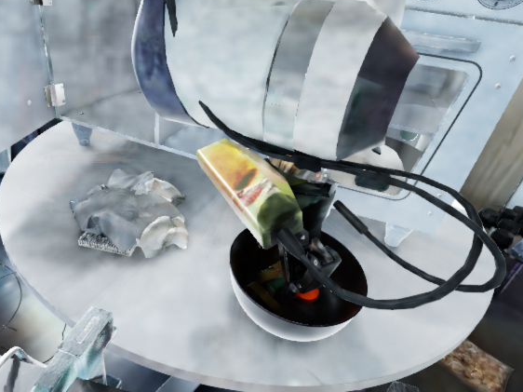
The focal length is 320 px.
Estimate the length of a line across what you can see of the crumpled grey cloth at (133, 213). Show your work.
True size: about 18.6 cm
Edges: (70, 208), (184, 217)
Apparent size = sqrt((184 - 70)^2 + (217 - 208)^2) = 114 px
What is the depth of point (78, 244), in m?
0.47
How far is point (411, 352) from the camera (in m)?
0.39
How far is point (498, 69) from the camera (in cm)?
37.7
